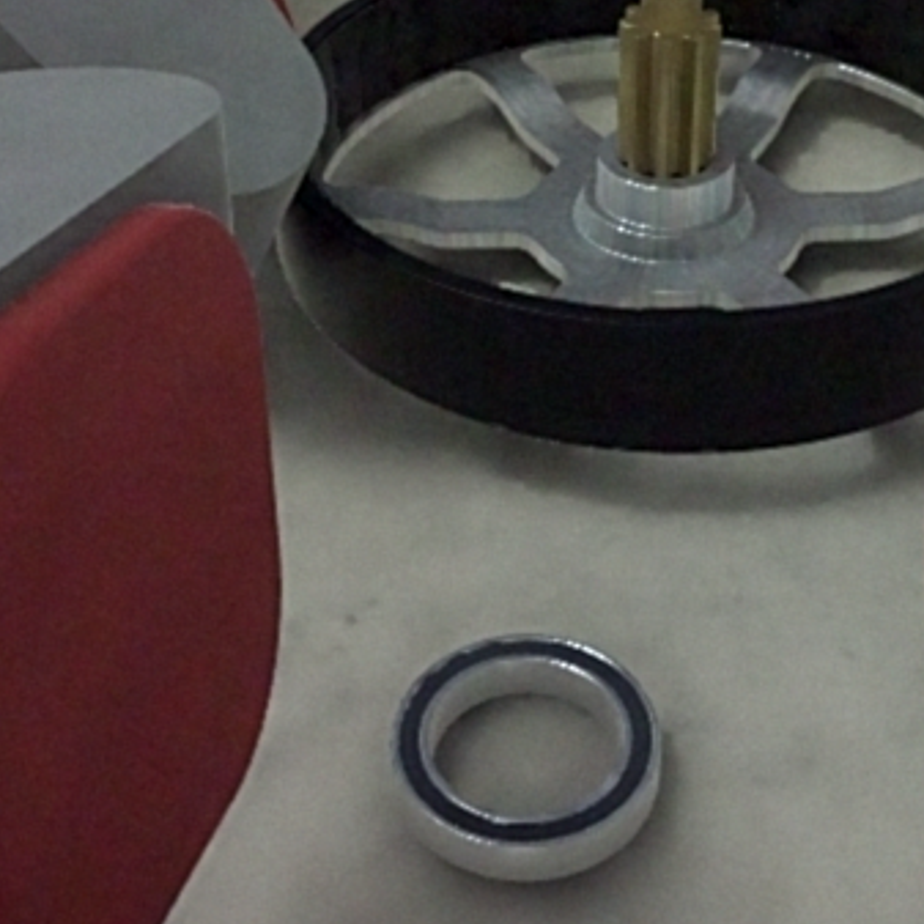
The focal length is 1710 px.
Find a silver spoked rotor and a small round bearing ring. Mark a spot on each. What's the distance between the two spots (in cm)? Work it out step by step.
Silver spoked rotor: pixel (673, 20), depth ~ 17.4 cm
Small round bearing ring: pixel (555, 834), depth ~ 12.5 cm
Gap across the image ~ 6.8 cm
Depth gap = 17.4 - 12.5 = 4.9 cm
Distance = sqrt(gap across the image**2 + depth gap**2) = sqrt(6.8**2 + 4.9**2) = 8.4 cm
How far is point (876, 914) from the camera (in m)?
0.12
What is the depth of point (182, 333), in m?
0.08
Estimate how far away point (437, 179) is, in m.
0.21
